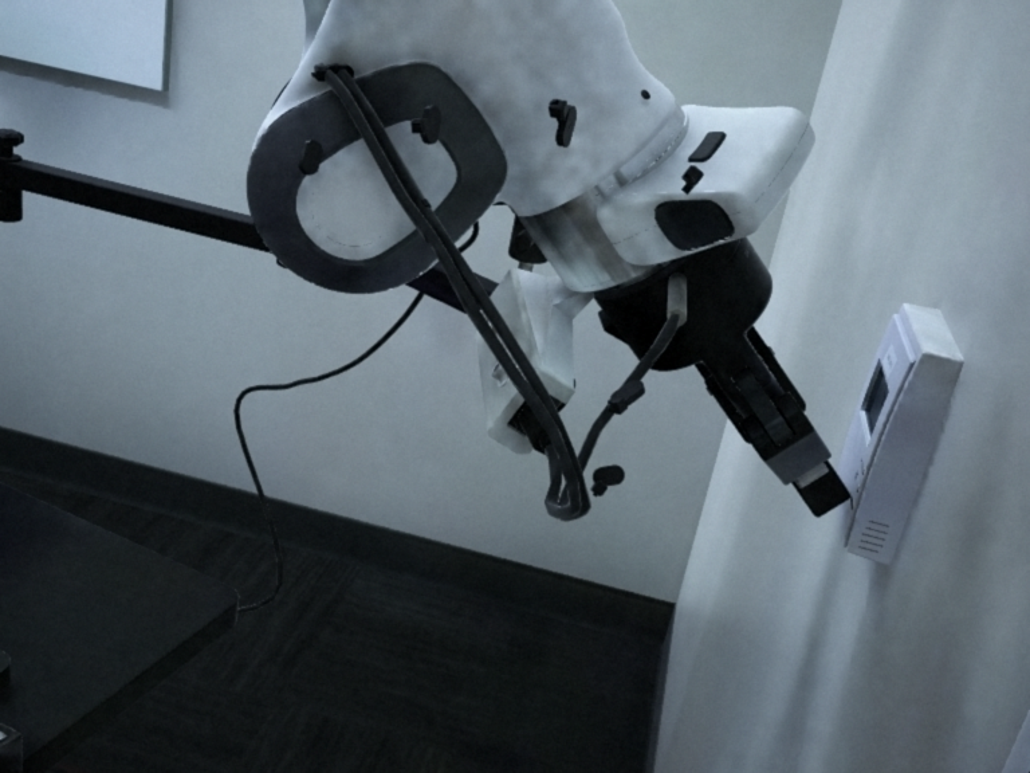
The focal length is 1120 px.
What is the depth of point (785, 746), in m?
0.736
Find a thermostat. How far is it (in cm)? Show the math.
Position in the image: (891, 434)
Endpoints: (849, 552), (937, 309)
Span in the image = √((937 − 849)² + (552 − 309)²) = 258 px
Real span ≈ 13.5 cm
Depth = focal length × real span / span in the image = 1120 × 13.5 / 258 = 58.6 cm
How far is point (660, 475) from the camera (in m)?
2.064
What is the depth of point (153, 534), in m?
2.245
